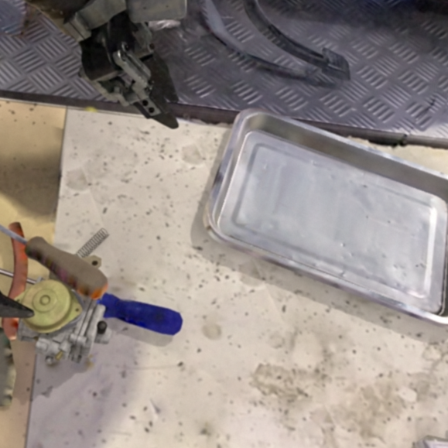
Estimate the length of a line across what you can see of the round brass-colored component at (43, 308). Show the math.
Physical span ≈ 5.2 cm
Edge pixels: (22, 321), (72, 291)
Apparent span = sqrt((72 - 22)^2 + (321 - 291)^2) = 58 px
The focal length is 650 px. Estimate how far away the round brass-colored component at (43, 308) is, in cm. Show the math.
Distance = focal length * physical span / apparent span = 650 * 5.2 / 58 = 58.3 cm
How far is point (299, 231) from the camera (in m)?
0.762
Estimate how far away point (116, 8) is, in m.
0.465
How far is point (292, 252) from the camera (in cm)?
74.5
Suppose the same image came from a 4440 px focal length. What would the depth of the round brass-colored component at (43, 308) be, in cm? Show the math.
Distance = focal length * physical span / apparent span = 4440 * 5.2 / 58 = 398.1 cm
